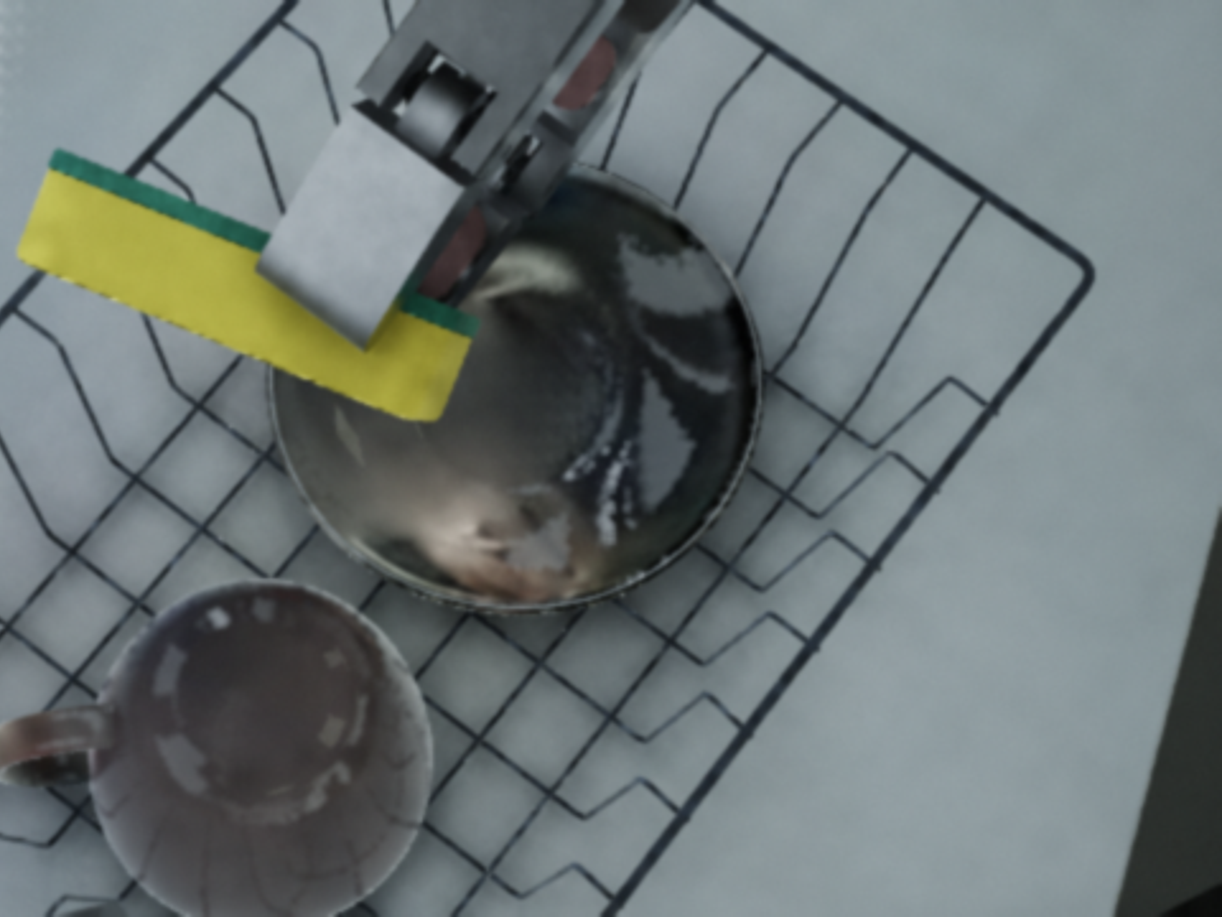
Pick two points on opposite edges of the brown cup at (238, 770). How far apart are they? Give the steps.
Actual span ≈ 10.3 cm
Edges: (117, 855), (402, 657)
Span in the image = √((402 - 117)² + (855 - 657)²) = 347 px
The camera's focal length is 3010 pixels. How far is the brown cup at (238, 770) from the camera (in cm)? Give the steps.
Distance = focal length · actual span / span in the image = 3010 · 10.3 / 347 = 89.3 cm
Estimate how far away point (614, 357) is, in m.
0.971
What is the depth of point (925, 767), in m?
0.938
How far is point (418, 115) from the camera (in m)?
0.696
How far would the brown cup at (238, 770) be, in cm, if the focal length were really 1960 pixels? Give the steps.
Distance = focal length · actual span / span in the image = 1960 · 10.3 / 347 = 58.2 cm
